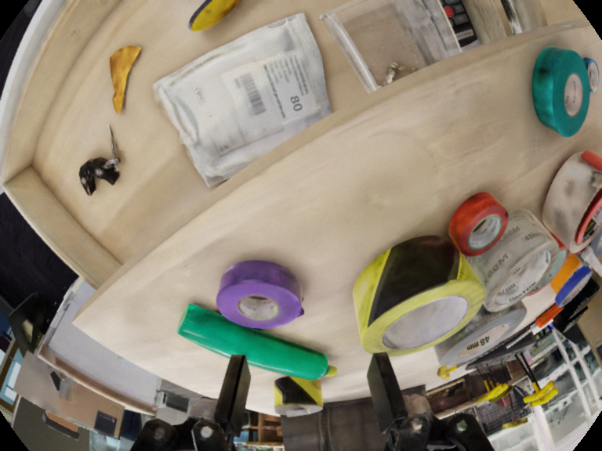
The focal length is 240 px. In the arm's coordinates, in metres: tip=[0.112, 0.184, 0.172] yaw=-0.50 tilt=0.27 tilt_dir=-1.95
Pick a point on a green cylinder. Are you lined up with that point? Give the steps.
Green cylinder: pixel (273, 354)
Spot straight below the gripper: (302, 248)
Gap right in the picture ≈ -0.032 m
Gap up in the picture ≈ -0.133 m
Picture right, in the arm's axes = (cos(yaw), sin(yaw)) = (cos(-0.50), sin(-0.50)) = (0.878, -0.479)
Picture up, in the arm's axes = (-sin(yaw), cos(yaw)) = (0.479, 0.878)
Move = gap right * picture right + gap up * picture up = -0.032 * (0.878, -0.479) + (-0.133) * (0.479, 0.878) = (-0.092, -0.101) m
Goal = tip + move = (0.112, 0.184) + (-0.092, -0.101) = (0.020, 0.083) m
Distance to move = sqrt((-0.092)^2 + (-0.101)^2) = 0.137 m
Lined up (within 0.02 m)? 0.137 >= 0.02, so no
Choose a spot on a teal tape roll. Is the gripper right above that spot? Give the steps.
Teal tape roll: pixel (549, 106)
Spot straight below the gripper: (302, 248)
Gap right in the picture ≈ 0.174 m
Gap up in the picture ≈ 0.134 m
Picture right, in the arm's axes = (cos(yaw), sin(yaw)) = (cos(-0.50), sin(-0.50)) = (0.878, -0.479)
Picture up, in the arm's axes = (-sin(yaw), cos(yaw)) = (0.479, 0.878)
Move = gap right * picture right + gap up * picture up = 0.174 * (0.878, -0.479) + 0.134 * (0.479, 0.878) = (0.217, 0.034) m
Goal = tip + move = (0.112, 0.184) + (0.217, 0.034) = (0.329, 0.218) m
Distance to move = sqrt(0.217^2 + 0.034^2) = 0.220 m
Lined up (within 0.02 m)? 0.220 >= 0.02, so no
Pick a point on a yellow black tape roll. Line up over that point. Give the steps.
Yellow black tape roll: pixel (432, 270)
Spot straight below the gripper: (302, 248)
Gap right in the picture ≈ 0.088 m
Gap up in the picture ≈ 0.008 m (measured in the arm's xy plane; from this camera angle, the point appears below the landing spot)
Picture right, in the arm's axes = (cos(yaw), sin(yaw)) = (cos(-0.50), sin(-0.50)) = (0.878, -0.479)
Picture up, in the arm's axes = (-sin(yaw), cos(yaw)) = (0.479, 0.878)
Move = gap right * picture right + gap up * picture up = 0.088 * (0.878, -0.479) + 0.008 * (0.479, 0.878) = (0.081, -0.035) m
Goal = tip + move = (0.112, 0.184) + (0.081, -0.035) = (0.193, 0.149) m
Distance to move = sqrt(0.081^2 + (-0.035)^2) = 0.088 m
Already lined up (within 0.02 m)? 0.088 >= 0.02, so no
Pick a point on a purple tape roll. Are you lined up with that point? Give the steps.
Purple tape roll: pixel (254, 272)
Spot straight below the gripper: (302, 248)
Gap right in the picture ≈ -0.035 m
Gap up in the picture ≈ -0.010 m
Picture right, in the arm's axes = (cos(yaw), sin(yaw)) = (cos(-0.50), sin(-0.50)) = (0.878, -0.479)
Picture up, in the arm's axes = (-sin(yaw), cos(yaw)) = (0.479, 0.878)
Move = gap right * picture right + gap up * picture up = -0.035 * (0.878, -0.479) + (-0.010) * (0.479, 0.878) = (-0.036, 0.008) m
Goal = tip + move = (0.112, 0.184) + (-0.036, 0.008) = (0.076, 0.192) m
Distance to move = sqrt((-0.036)^2 + 0.008^2) = 0.037 m
Lined up (within 0.02 m)? 0.037 >= 0.02, so no
